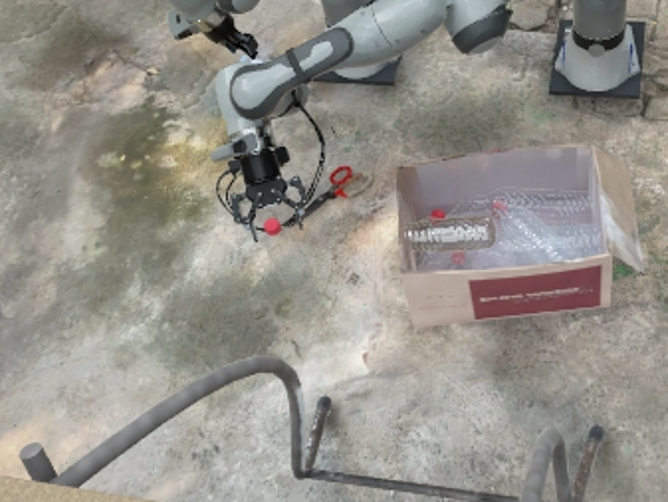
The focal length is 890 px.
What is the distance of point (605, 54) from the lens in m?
1.868

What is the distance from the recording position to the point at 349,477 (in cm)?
143.3

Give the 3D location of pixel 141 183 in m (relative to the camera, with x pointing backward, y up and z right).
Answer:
(-2.113, 0.157, -0.444)

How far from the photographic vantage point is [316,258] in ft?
6.156

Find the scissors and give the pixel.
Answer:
(335,187)

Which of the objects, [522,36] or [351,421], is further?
[522,36]

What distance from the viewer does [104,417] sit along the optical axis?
1.789 metres

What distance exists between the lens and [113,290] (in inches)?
77.27

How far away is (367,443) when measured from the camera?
1.616m

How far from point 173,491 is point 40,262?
67.4 centimetres

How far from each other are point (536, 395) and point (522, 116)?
683mm

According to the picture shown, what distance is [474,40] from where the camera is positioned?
158.7cm

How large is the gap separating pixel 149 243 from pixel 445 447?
32.55 inches

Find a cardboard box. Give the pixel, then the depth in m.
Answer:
(431,284), 1.606 m

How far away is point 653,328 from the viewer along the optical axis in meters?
1.608

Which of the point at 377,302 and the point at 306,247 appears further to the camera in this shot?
the point at 306,247

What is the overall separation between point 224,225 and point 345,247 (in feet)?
0.942

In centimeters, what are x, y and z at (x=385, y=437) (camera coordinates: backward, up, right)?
(-161.4, -33.6, 9.4)

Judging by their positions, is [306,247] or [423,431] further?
[306,247]

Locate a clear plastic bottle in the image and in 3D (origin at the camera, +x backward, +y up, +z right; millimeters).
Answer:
[472,235], at (-1638, 29, 257)
